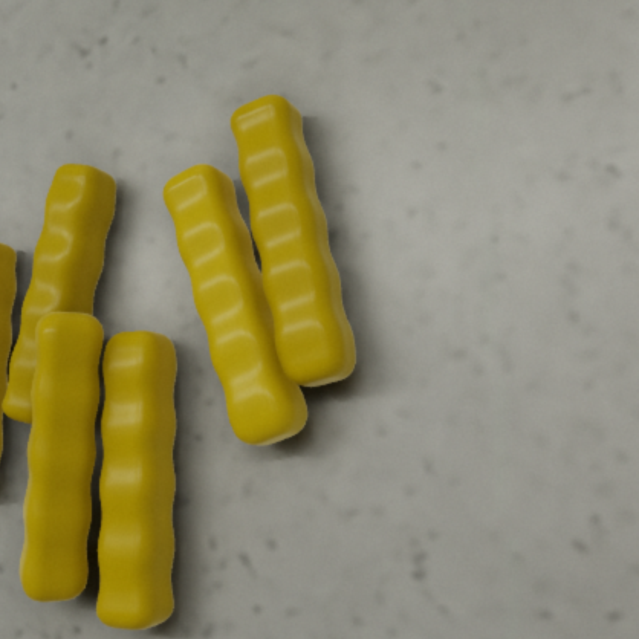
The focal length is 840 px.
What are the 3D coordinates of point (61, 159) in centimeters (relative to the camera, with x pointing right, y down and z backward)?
(-5.7, -3.5, -18.1)

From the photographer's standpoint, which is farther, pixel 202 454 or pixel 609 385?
pixel 202 454

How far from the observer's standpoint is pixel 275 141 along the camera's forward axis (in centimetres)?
14.7

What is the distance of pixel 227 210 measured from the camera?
152mm

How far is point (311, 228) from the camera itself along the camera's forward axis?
0.474ft

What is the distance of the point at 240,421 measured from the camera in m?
0.143

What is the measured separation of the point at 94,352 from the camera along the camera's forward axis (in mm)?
152

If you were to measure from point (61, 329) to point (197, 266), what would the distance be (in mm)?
27

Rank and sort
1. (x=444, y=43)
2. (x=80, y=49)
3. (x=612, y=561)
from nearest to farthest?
(x=612, y=561) < (x=444, y=43) < (x=80, y=49)

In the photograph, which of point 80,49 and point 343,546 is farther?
point 80,49

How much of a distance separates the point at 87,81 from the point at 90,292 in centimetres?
4.9

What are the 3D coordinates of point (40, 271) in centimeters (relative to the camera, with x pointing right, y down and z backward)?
(-5.5, -1.0, -16.4)

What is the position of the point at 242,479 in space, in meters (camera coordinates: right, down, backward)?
(-0.014, 0.029, -0.154)

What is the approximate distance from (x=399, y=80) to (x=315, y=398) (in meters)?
0.059

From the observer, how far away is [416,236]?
5.80 inches

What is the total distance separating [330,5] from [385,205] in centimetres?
4.2

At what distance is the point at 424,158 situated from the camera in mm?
149

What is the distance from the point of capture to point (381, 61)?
6.08 inches

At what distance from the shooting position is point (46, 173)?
18.2cm

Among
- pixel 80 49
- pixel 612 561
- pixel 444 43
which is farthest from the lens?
pixel 80 49

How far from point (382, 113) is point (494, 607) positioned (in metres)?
0.085

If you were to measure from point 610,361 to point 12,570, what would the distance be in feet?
0.400
